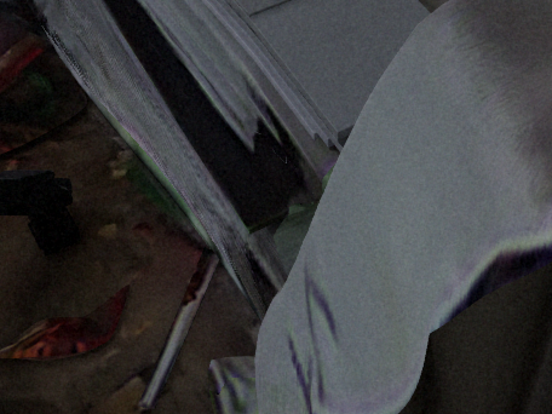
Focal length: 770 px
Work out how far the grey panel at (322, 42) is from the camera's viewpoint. 32.2 in or so.
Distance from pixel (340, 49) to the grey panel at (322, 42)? Approximately 0.8 in.
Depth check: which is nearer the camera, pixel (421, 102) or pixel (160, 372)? Should be pixel (421, 102).
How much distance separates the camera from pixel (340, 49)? The depth is 32.0 in.
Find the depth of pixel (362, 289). Approximately 19.9 in.
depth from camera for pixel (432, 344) Its depth is about 16.1 in.
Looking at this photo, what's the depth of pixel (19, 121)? It's about 54.8 in away.
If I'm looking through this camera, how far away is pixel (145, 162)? Depth: 51.1 in.
